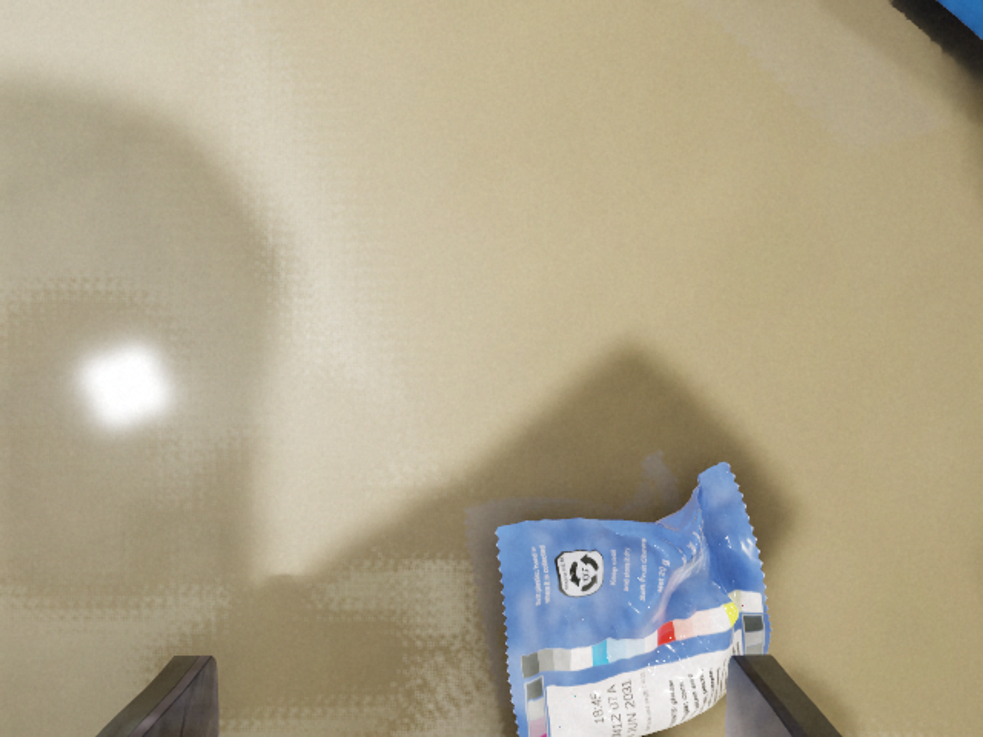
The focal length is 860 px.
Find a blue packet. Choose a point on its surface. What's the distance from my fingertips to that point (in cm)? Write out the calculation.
Where the fingertips would meet: at (475, 680), depth ≈ 15.9 cm
Blue packet: at (578, 627), depth ≈ 21.7 cm
Forward = object depth - fingertip depth = 21.7 - 15.9 = 5.8 cm
Right of the fingertips ≈ 2.5 cm
Down from the fingertips ≈ 0.8 cm
Total distance = √(forward² + right² + down²) = √(5.8² + 2.5² + 0.8²) = 6.4 cm
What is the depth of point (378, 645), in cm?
22.1
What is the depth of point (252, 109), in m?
0.217
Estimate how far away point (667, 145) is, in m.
0.244
